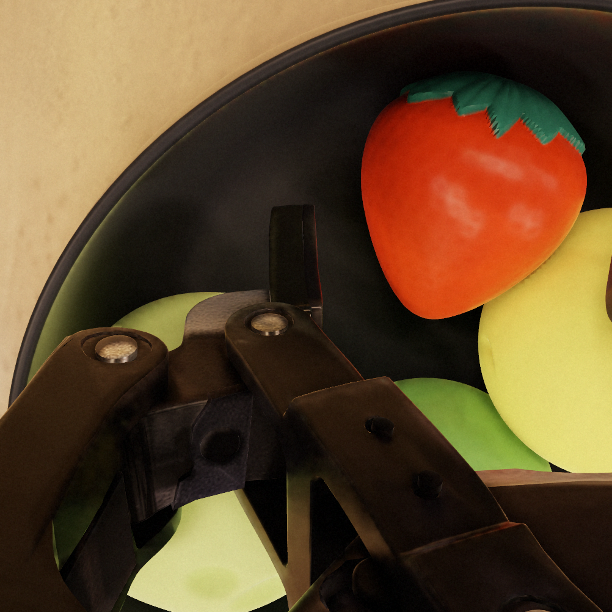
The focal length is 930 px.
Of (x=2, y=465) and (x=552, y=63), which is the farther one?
(x=552, y=63)

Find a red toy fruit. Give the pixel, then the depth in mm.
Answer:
(489,193), 169 mm

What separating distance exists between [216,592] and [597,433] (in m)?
0.079

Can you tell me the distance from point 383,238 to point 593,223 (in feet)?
0.144

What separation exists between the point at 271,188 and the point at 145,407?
110mm

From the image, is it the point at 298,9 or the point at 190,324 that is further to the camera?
the point at 298,9

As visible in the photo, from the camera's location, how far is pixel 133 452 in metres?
0.110

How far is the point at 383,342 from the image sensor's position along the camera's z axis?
0.771ft

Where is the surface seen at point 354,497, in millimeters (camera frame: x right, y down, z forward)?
(4, 17, 85)

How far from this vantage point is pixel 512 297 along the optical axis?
0.193m

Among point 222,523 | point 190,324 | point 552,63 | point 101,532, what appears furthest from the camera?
point 552,63

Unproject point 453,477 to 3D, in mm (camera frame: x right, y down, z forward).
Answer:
(14, 16, 86)

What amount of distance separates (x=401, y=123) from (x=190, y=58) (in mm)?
50

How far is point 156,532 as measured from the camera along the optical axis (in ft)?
0.375

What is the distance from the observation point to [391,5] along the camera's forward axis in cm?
14.3

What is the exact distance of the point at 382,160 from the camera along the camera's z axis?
0.180m

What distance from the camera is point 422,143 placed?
0.172 m

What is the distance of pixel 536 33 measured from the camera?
0.175m
